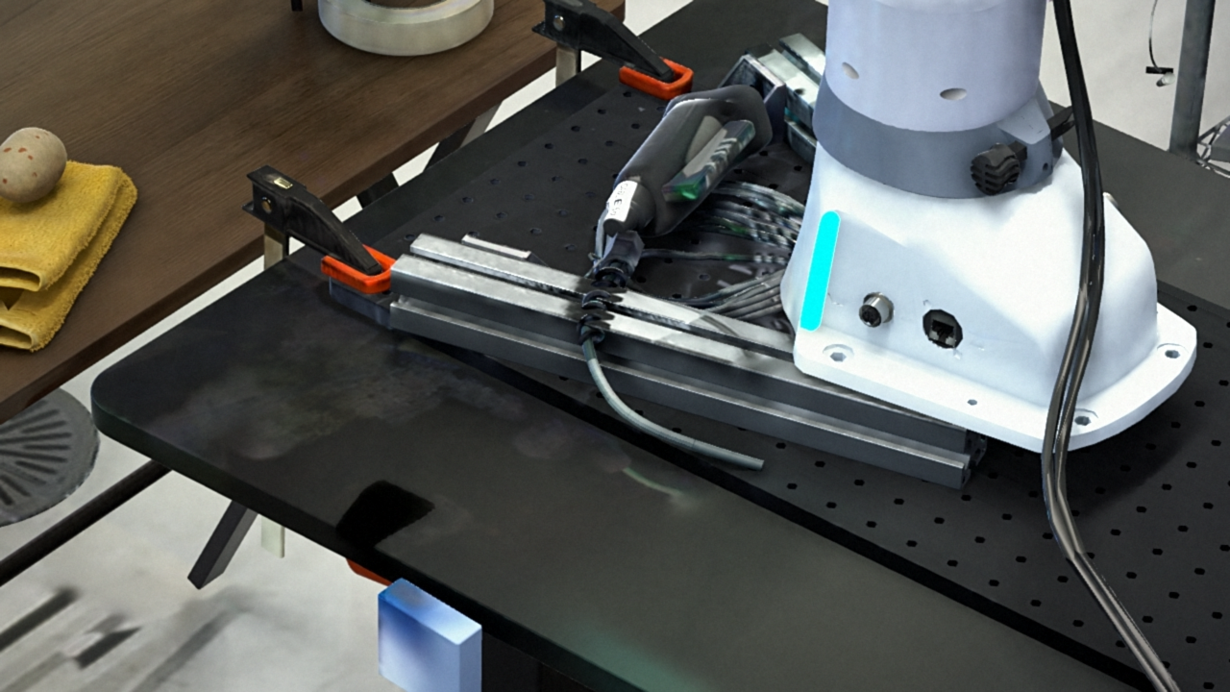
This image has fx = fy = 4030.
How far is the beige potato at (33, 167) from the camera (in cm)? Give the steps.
True size ≈ 4.5 cm
Edges: (33, 128), (33, 200)
Size in pixels = 200 - 128 = 72 px
Depth = focal length * true size / size in pixels = 4030 * 4.5 / 72 = 251.9 cm
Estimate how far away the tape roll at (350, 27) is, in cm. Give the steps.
True size ≈ 10.3 cm
Edges: (324, 27), (485, 27)
Size in pixels = 485 - 324 = 161 px
Depth = focal length * true size / size in pixels = 4030 * 10.3 / 161 = 257.8 cm
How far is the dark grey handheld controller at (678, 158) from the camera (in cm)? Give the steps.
True size ≈ 4.7 cm
Edges: (653, 130), (709, 193)
Size in pixels = sqrt((709 - 653)^2 + (193 - 130)^2) = 84 px
Depth = focal length * true size / size in pixels = 4030 * 4.7 / 84 = 225.5 cm
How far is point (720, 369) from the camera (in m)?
2.110
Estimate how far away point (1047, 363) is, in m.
2.039
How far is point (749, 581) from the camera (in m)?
2.038
